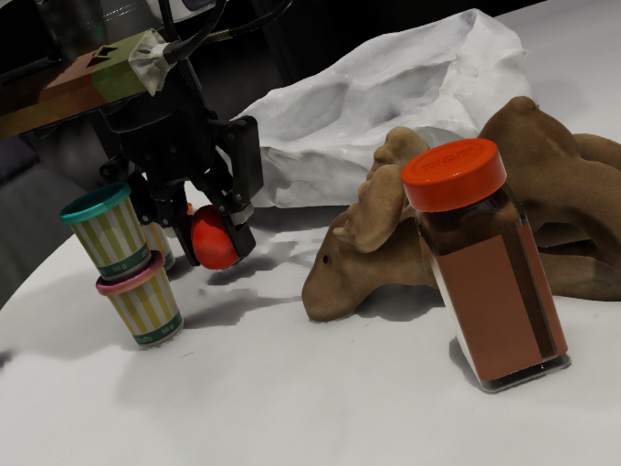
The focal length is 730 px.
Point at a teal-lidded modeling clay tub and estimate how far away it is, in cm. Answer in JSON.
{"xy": [104, 238], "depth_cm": 48.6}
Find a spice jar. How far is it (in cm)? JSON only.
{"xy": [494, 237], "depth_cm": 31.1}
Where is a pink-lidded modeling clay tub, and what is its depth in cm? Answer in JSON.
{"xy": [152, 302], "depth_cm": 50.4}
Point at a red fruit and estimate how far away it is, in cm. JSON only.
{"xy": [206, 234], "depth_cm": 55.3}
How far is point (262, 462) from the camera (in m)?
0.353
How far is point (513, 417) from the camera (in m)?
0.315
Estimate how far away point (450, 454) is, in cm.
30.9
